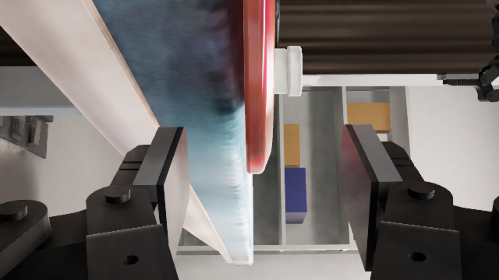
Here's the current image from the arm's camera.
Query: What's the approach-axis offset to the spot at [242, 73] from the fingertips? A rough figure will do.
Result: Close to 0.04 m.
Query: How far ahead of the fingertips, in the direction they point, is the spot at [223, 179]? A rough figure will do.
Result: Close to 0.14 m.
Query: How far does the spot at [210, 45] sit from the gripper fingertips? A rough figure will do.
Result: 0.03 m.
Query: Compute the x-y correction (tool frame, no approach) needed to point the gripper at the spot at [223, 179]. A rough figure will do.
Result: Needs 0.02 m to the left and 0.07 m down to point at the spot at [223, 179].
